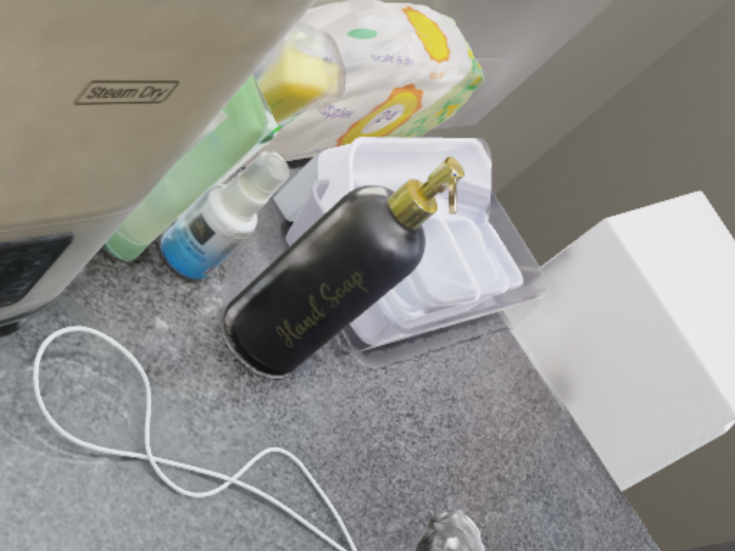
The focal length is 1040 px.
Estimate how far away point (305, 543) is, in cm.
72.3
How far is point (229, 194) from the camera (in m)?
0.72
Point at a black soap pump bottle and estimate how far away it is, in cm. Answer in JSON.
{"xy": [324, 281], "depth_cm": 70.9}
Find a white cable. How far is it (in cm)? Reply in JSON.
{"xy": [151, 458], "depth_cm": 65.2}
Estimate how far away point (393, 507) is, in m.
0.81
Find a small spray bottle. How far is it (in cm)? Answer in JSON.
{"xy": [236, 220], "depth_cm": 73.1}
